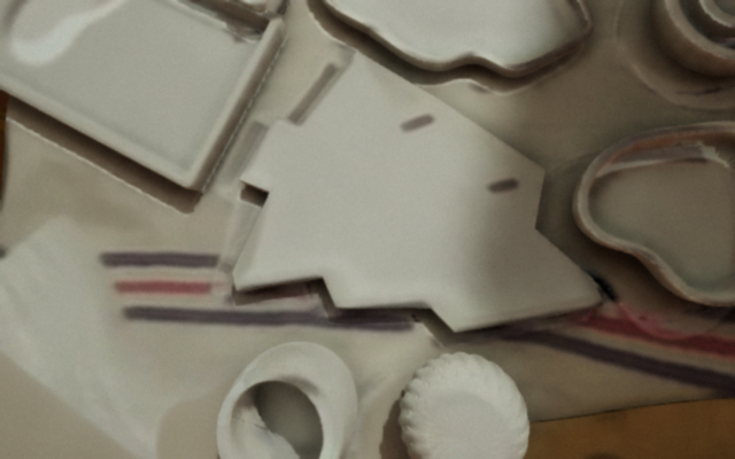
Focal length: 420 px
Input: Is the distance from the camera to point <12, 457> smaller than the distance from the camera to point <535, 170>? Reply YES or NO.
Output: NO.
Input: Measured from the camera, is point <37, 334> farther than the flat fir tree cast at <440, 184>? Reply YES or NO.
Output: YES.
Input: What's the range from the camera to point <331, 134> in mm?
Output: 190
Input: Compute the norm of the vector from the flat fir tree cast at <440, 184> to point <331, 134>. I need it in mm.
Output: 54
Input: How far from the camera would you say point <292, 351> is in mm?
Output: 162
Input: Depth estimate for point <542, 290>, please. I need it in mm.
Output: 170
